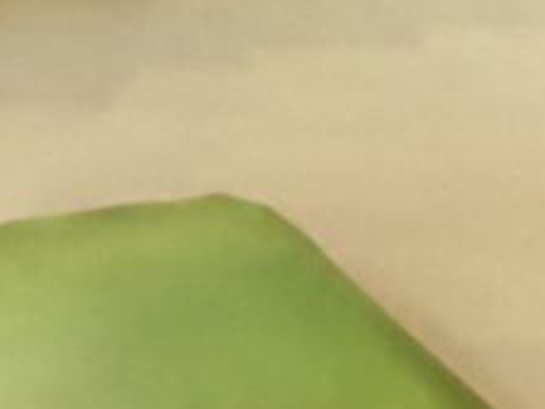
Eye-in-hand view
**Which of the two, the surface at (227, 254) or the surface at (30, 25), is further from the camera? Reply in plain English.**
The surface at (30, 25) is further away.

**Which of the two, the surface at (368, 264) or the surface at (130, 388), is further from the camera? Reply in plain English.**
The surface at (368, 264) is further away.

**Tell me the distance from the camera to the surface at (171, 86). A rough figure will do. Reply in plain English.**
Its depth is about 21 cm.

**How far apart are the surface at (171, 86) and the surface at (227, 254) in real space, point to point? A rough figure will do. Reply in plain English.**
Estimated: 10 cm.

